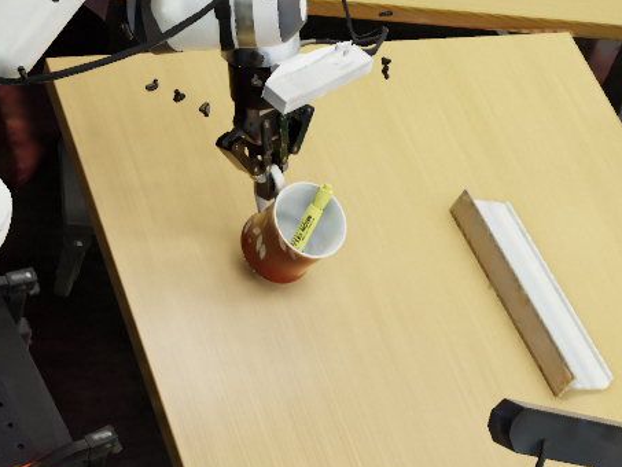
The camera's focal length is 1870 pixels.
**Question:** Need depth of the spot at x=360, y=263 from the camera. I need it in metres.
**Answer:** Roughly 2.24 meters.

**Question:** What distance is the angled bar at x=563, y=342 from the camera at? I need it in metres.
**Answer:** Roughly 2.21 meters.

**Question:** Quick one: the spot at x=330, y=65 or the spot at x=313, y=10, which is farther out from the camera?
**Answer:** The spot at x=313, y=10.

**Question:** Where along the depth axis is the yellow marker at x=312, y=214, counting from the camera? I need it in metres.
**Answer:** Roughly 2.13 meters.

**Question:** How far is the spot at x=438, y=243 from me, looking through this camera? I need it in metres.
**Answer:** Roughly 2.29 meters.

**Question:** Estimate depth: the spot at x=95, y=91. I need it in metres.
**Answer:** Roughly 2.32 meters.

